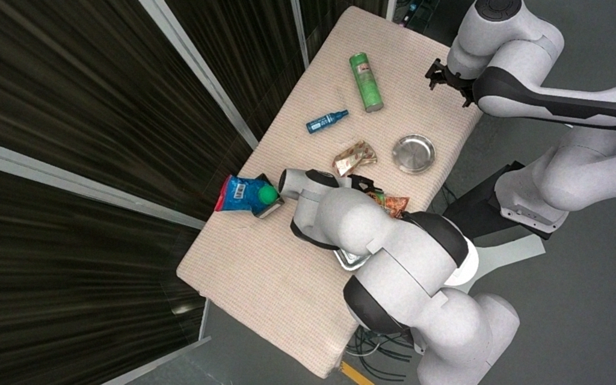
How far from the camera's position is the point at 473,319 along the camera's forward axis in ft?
1.742

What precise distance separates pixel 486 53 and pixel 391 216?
55.1cm

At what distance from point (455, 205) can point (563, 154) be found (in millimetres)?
889

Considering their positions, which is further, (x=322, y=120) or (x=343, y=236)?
(x=322, y=120)

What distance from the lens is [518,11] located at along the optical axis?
0.595 m

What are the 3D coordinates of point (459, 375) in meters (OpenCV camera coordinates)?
(0.283, 0.341, 0.674)

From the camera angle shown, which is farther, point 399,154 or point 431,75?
point 399,154

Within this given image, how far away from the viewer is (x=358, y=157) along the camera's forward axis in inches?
47.45

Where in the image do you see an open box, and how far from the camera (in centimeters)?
(278, 204), 120.5 centimeters

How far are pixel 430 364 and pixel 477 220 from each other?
32.11 inches

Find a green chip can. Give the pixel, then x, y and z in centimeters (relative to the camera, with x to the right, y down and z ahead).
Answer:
(361, 66), at (18.6, -43.6, 124.6)

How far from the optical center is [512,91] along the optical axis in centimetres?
60.3

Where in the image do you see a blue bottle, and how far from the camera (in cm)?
[311,126], 124.5 cm

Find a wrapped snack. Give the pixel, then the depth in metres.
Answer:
(344, 166), 1.205 metres

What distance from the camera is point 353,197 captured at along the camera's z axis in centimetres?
62.1

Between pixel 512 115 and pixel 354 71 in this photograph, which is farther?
pixel 354 71

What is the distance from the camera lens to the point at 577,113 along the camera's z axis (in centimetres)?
57.2

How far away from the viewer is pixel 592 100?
0.551 meters

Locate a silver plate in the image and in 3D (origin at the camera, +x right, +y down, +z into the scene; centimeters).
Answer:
(413, 155), at (35.7, -12.5, 122.0)

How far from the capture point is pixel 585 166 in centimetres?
75.8

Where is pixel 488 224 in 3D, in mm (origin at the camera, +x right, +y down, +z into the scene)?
(677, 121, 1355)

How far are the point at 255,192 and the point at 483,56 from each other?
747 millimetres
